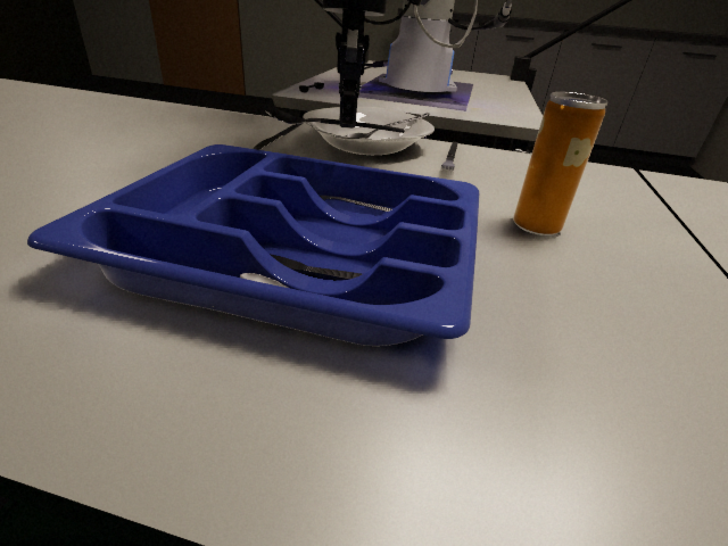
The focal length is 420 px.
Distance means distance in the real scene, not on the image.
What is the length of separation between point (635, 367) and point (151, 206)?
46.7cm

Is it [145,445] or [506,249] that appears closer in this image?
[145,445]

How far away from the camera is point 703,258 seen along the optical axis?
472mm

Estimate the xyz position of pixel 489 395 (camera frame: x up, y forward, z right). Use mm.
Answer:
(-83, 284, 85)

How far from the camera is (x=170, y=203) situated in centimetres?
46.8

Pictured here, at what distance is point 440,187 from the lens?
0.484 meters

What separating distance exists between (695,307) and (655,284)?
39mm

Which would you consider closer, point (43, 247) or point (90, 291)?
point (43, 247)

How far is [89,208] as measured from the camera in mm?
370

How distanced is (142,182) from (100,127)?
39.7cm

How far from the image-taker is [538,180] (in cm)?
46.4

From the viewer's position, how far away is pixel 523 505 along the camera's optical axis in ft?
0.731

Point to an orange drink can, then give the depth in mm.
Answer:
[532, 213], 481 mm

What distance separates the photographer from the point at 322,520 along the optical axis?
0.687 feet

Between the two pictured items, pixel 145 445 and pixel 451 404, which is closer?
pixel 145 445

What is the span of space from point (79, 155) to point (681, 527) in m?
0.752

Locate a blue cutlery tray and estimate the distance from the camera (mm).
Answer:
(410, 280), 330 mm

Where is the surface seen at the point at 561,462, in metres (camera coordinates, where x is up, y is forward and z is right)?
(-0.111, 0.246, 0.115)

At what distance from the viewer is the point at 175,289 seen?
0.328 metres
